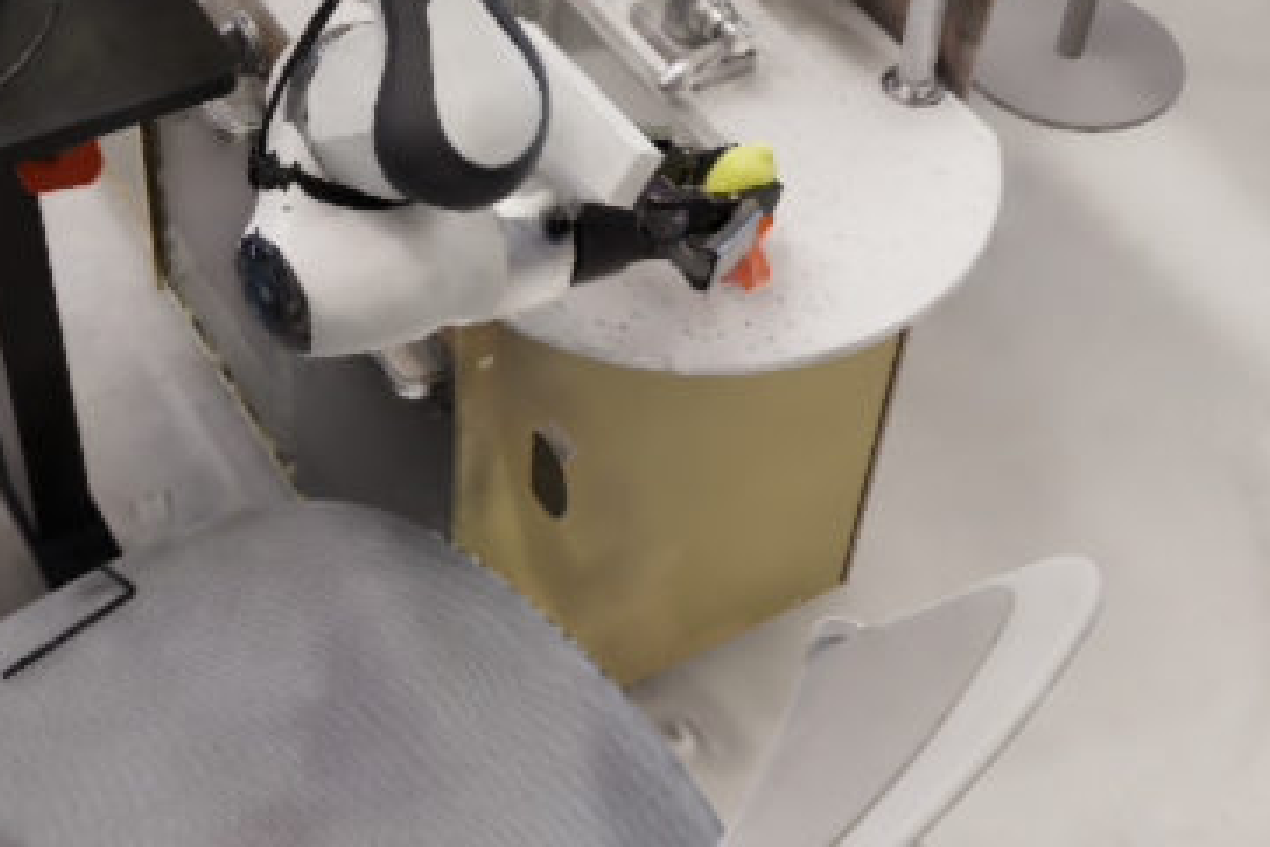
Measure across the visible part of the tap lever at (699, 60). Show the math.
Actual span: about 7.3 cm
Endpoints: (666, 94), (741, 19)
Apparent span = sqrt((741 - 666)^2 + (94 - 19)^2) = 106 px
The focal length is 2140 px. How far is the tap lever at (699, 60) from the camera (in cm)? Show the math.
Distance from the camera = focal length * actual span / apparent span = 2140 * 7.3 / 106 = 147.4 cm
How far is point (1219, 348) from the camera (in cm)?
211.8
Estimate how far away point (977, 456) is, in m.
2.008
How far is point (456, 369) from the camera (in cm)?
142.5
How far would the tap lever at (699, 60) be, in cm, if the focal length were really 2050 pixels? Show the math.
Distance from the camera = focal length * actual span / apparent span = 2050 * 7.3 / 106 = 141.2 cm
